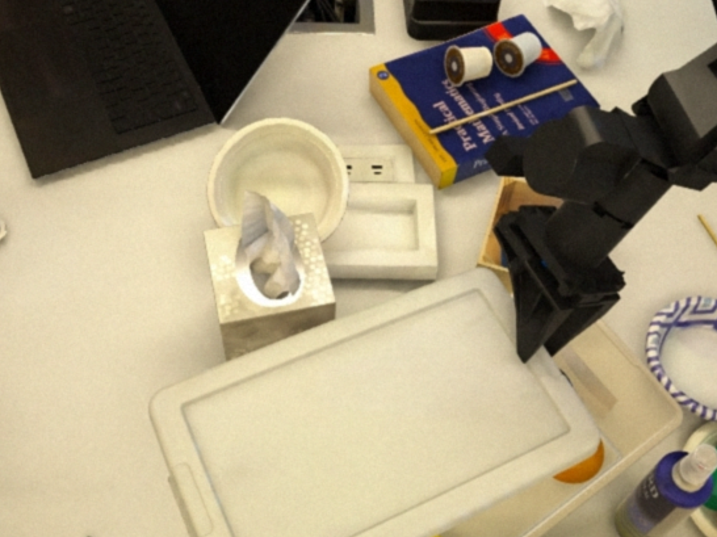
Input: Camera-to-black box at (465, 4) range (cm)? No need to be exact. Reply in plain English.
Output: In this image, the depth of the black box at (465, 4) is roughly 120 cm.
Input: Would you say the white lid at (248, 478) sits under 30 cm away from the camera?
Output: Nope
Input: Tell me how far into the scene the surface at (491, 290) sits, measured from the camera. Measure in cm. No need to be exact. Reply in plain English.
Output: The camera's distance to the surface at (491, 290) comes out to 83 cm.
